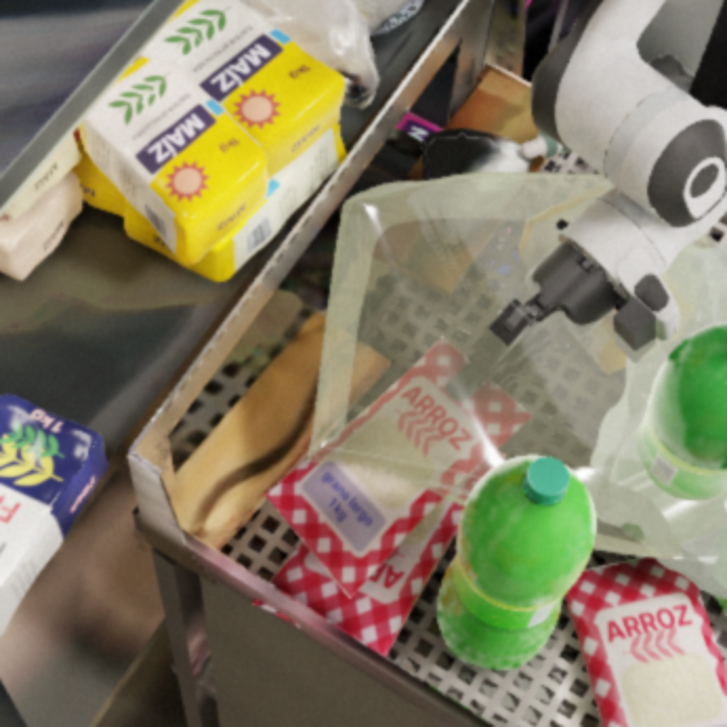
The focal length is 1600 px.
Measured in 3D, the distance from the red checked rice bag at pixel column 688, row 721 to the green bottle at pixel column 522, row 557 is 1 ft.
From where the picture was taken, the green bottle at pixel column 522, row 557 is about 4 ft away.
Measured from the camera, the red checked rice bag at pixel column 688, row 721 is 4 ft away.
